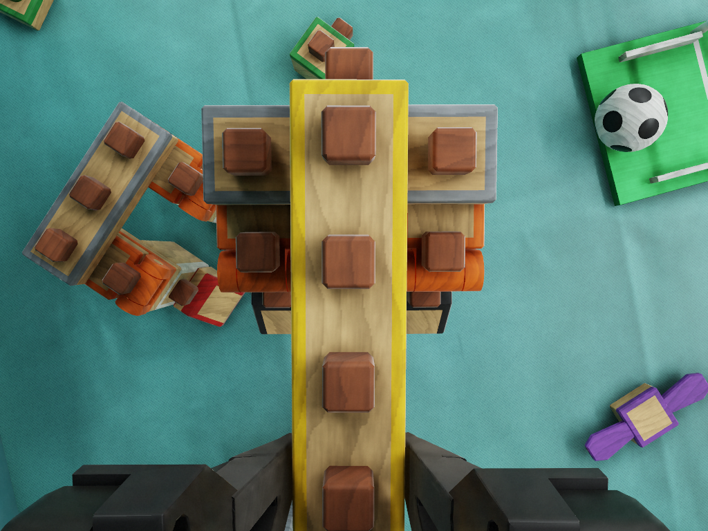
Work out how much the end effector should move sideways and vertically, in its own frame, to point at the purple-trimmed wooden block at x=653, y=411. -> 211 millimetres to the right / 56 millimetres down
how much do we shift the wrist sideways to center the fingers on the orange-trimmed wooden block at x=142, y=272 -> 115 millimetres to the left
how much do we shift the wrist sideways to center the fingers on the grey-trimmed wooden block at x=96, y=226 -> 133 millimetres to the left
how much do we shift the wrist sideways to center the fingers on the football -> 176 millimetres to the right
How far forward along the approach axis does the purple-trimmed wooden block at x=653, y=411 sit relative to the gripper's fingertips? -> approximately 209 millimetres
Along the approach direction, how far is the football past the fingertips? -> approximately 185 millimetres
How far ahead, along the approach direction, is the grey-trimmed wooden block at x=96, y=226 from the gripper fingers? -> approximately 119 millimetres
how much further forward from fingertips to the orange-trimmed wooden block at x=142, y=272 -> approximately 134 millimetres
